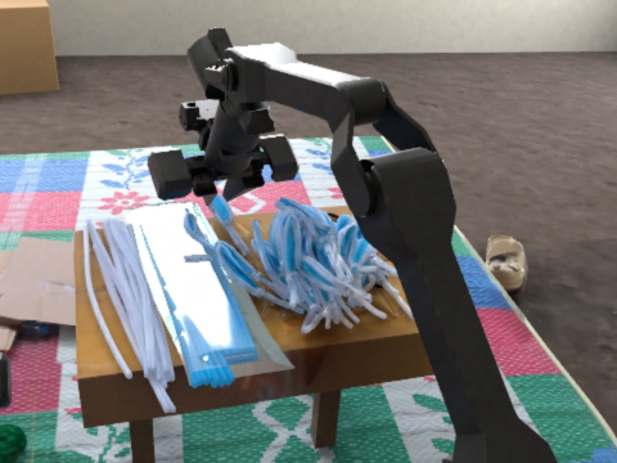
Q: What's the z-distance of the dark green disc near column 1, row 446 from the camera?
A: 92 centimetres.
Q: checking depth order, the spot at column 145, row 328 or the spot at column 58, row 243 nearer the camera?
A: The spot at column 145, row 328.
Q: Which is further off, the spot at column 365, row 99 or the spot at column 140, row 385?
A: The spot at column 140, row 385.
Q: If I'm looking through this camera, how far away is the spot at column 429, row 443?
A: 98 centimetres.
Q: What depth does the camera see the spot at column 130, row 414 at?
A: 72 centimetres.
